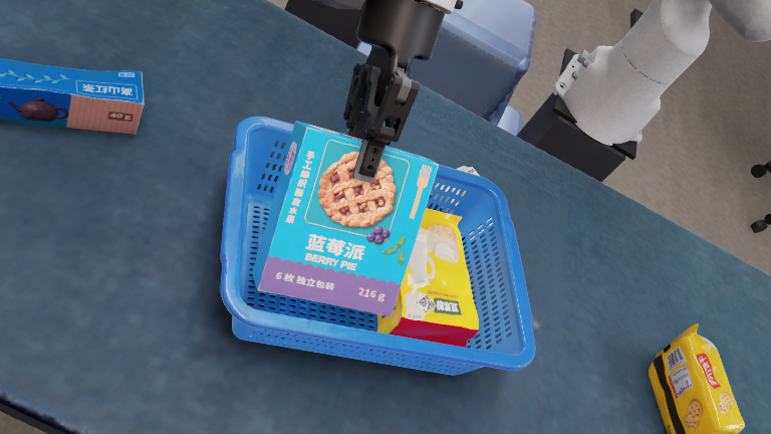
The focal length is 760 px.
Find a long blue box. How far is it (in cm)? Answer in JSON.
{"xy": [40, 96], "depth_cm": 81.0}
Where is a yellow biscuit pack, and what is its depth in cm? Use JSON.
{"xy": [708, 394], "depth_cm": 92.9}
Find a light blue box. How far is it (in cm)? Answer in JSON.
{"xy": [315, 234], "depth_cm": 71.8}
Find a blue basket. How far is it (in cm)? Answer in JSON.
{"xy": [250, 134], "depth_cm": 83.0}
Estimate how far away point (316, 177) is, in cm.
70.5
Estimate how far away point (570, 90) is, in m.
1.32
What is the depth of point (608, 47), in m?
1.33
